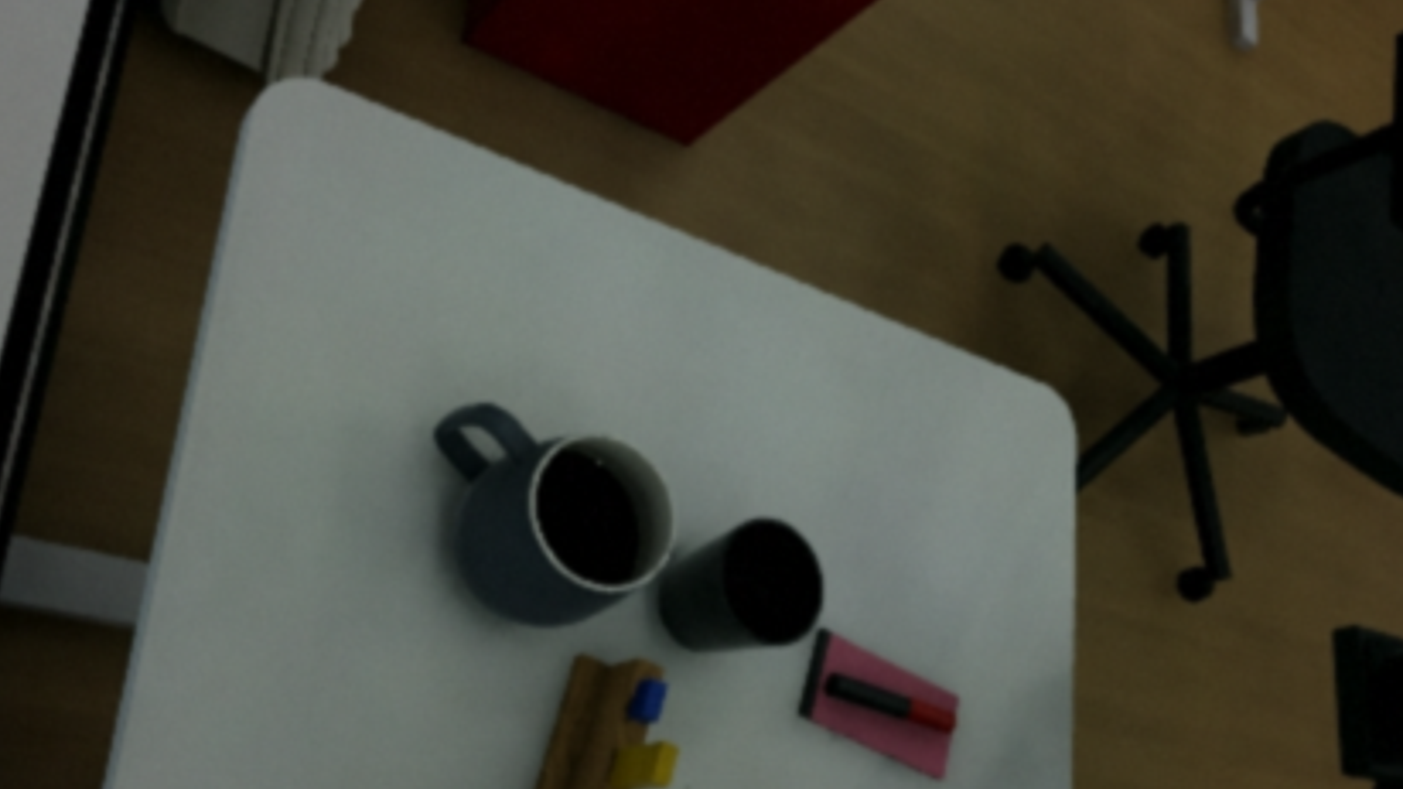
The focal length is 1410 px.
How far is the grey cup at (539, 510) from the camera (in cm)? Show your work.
Real size ≈ 10.7 cm
Edges: (454, 525), (668, 489)
Size in pixels = √((668 - 454)² + (525 - 489)²) = 217 px
Distance = focal length × real size / size in pixels = 1410 × 10.7 / 217 = 69.5 cm
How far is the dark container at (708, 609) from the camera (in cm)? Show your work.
Real size ≈ 9.0 cm
Edges: (658, 585), (821, 585)
Size in pixels = 821 - 658 = 163 px
Distance = focal length × real size / size in pixels = 1410 × 9.0 / 163 = 77.9 cm
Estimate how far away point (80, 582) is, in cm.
125.7
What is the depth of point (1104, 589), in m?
2.166
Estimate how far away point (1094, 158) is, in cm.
235.9
